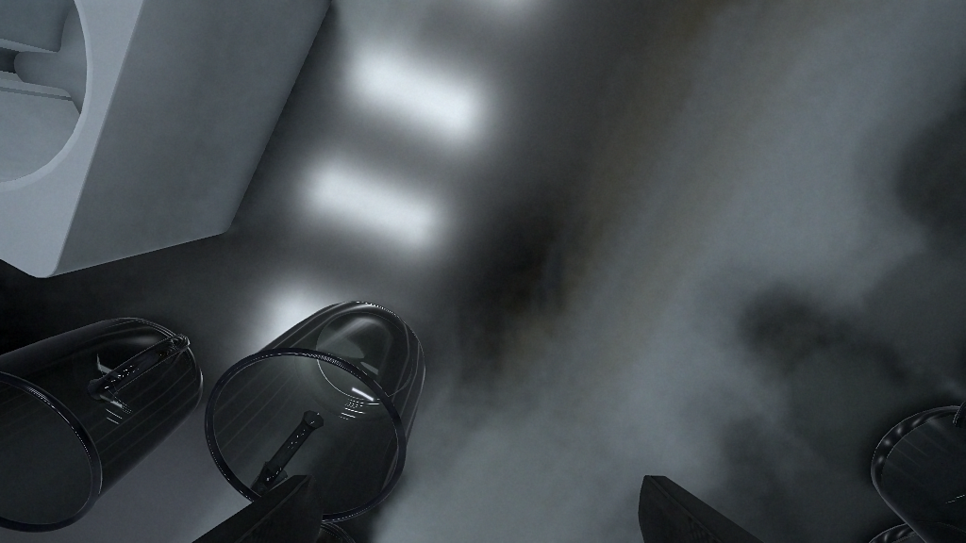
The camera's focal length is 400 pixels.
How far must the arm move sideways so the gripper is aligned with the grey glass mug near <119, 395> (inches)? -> 4.4 in to the left
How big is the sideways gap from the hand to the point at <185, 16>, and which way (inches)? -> 2.3 in to the left
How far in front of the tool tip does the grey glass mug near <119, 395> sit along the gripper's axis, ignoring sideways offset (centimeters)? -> 3.1 cm
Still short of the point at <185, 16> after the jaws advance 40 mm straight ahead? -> no
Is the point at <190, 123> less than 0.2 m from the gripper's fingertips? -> yes
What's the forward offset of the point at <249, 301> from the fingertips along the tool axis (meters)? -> 0.065 m
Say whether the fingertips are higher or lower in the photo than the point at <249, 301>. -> lower
